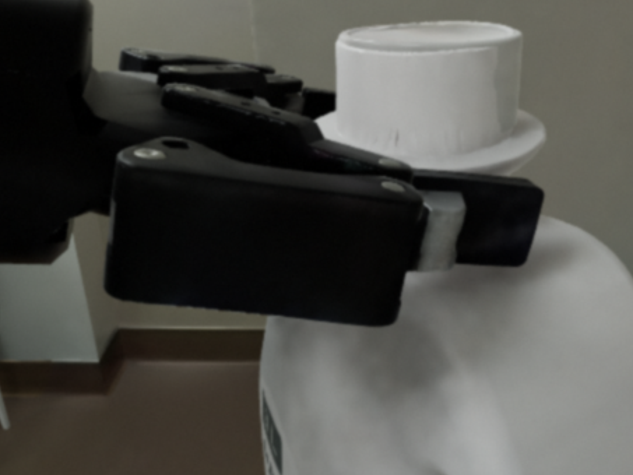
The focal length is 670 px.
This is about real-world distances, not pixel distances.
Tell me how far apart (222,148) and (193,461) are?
199.3 centimetres

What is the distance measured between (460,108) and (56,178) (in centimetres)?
10.6

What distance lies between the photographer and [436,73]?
17.6cm

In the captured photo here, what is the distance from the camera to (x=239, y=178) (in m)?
0.120

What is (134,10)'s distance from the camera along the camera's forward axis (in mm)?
1853

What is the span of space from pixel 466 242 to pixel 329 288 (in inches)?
1.96

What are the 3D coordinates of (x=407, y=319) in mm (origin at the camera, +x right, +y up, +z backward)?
(23, -20, -177)

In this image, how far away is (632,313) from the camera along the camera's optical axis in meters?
0.181

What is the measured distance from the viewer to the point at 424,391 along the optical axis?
0.175m

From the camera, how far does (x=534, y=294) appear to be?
17.7 centimetres

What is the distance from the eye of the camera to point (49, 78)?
14.1 cm

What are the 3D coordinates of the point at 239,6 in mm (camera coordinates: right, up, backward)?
(-218, 666, -1825)

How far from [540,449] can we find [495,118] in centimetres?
8.5

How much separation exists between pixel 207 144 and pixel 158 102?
3.0 centimetres

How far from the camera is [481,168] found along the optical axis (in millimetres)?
178

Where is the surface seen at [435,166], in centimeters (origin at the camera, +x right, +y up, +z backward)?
(3.2, 2.0, -17.8)

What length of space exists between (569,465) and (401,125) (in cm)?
9.2

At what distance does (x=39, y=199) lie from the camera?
0.479 ft
